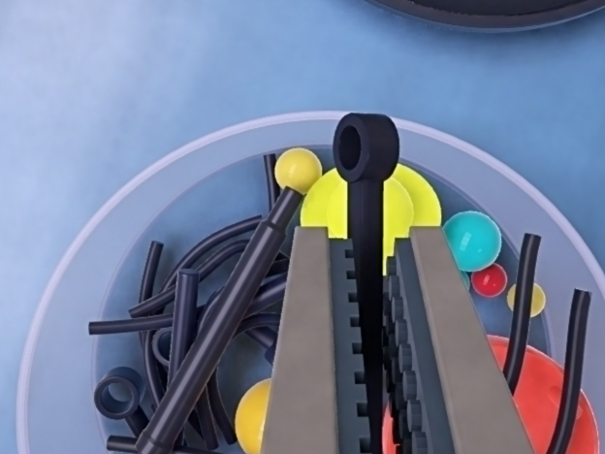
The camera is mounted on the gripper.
[INFO] deeper of the point at [291, 163] and the point at [493, 391]: the point at [291, 163]
[INFO] the thin black rod at [210, 437] to the pale yellow bead at [298, 165] dist: 3 in
[INFO] range the point at [371, 261] to the point at [291, 163]: 3 in
[INFO] distance the point at [103, 107] to the point at [367, 2]: 3 in
[INFO] the point at [257, 325] range from camera: 7 in
[INFO] larger camera distance the point at [411, 326] or the point at [103, 107]: the point at [103, 107]
[INFO] which nearer the pale yellow bead at [298, 165] or the point at [371, 261]: the point at [371, 261]
[INFO] measured depth of the thin black rod at [210, 437]: 7 in
